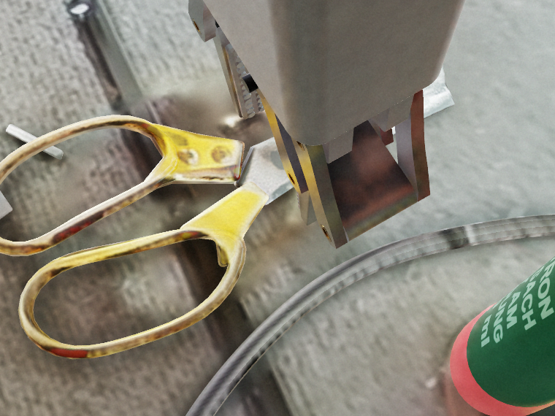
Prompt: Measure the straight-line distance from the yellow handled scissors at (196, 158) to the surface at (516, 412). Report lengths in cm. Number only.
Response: 15.1

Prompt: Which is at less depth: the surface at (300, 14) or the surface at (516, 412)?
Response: surface at (300, 14)

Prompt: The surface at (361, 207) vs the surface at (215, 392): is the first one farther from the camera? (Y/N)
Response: N

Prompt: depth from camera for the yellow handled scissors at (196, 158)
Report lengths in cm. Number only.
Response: 29.0

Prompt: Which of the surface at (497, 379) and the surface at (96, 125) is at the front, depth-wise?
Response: surface at (497, 379)

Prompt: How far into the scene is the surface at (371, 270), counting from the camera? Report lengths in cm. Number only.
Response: 28.5

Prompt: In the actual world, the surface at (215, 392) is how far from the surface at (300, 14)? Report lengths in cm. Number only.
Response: 17.0

